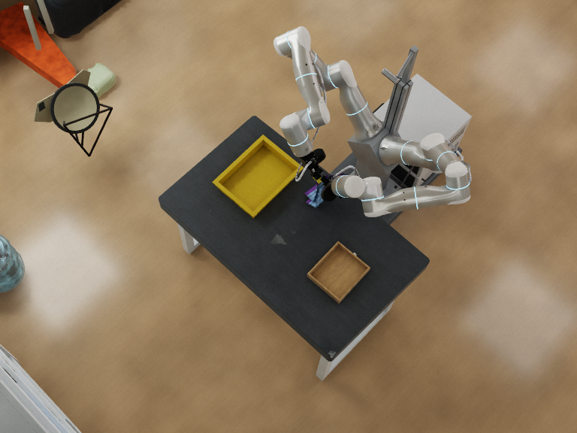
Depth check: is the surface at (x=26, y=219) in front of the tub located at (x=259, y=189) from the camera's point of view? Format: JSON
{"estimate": false}
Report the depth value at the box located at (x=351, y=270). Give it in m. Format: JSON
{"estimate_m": 3.98}
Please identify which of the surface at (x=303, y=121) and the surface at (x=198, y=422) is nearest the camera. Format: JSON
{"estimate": "surface at (x=303, y=121)"}
